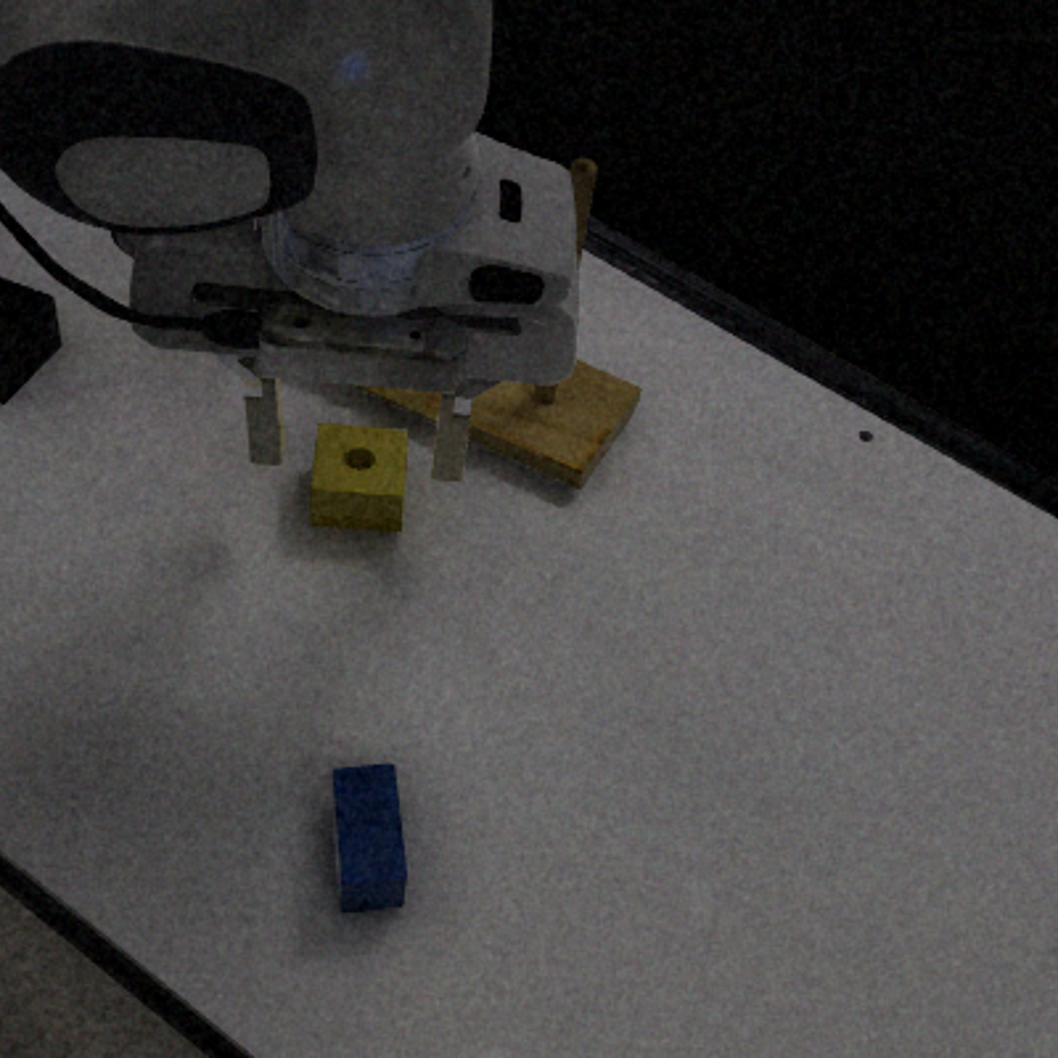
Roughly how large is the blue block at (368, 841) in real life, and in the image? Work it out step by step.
True span ≈ 6.6 cm
Opposite edges: (362, 764), (374, 909)
Span in pixels = √((374 - 362)² + (909 - 764)²) = 145 px
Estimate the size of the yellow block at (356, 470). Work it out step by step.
True span ≈ 4.9 cm
Opposite edges: (312, 468), (404, 474)
Span in pixels = √((404 - 312)² + (474 - 468)²) = 92 px
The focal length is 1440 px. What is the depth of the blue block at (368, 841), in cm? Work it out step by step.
Distance = focal length × true span / span in pixels = 1440 × 6.6 / 145 = 65.5 cm
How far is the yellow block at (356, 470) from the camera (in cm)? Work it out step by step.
Distance = focal length × true span / span in pixels = 1440 × 4.9 / 92 = 76.7 cm
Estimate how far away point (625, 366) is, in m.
0.925
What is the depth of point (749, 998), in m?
0.657
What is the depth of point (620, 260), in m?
1.022
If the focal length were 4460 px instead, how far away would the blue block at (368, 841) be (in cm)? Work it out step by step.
Distance = focal length × true span / span in pixels = 4460 × 6.6 / 145 = 203.0 cm
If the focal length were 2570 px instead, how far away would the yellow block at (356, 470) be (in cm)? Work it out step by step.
Distance = focal length × true span / span in pixels = 2570 × 4.9 / 92 = 136.9 cm
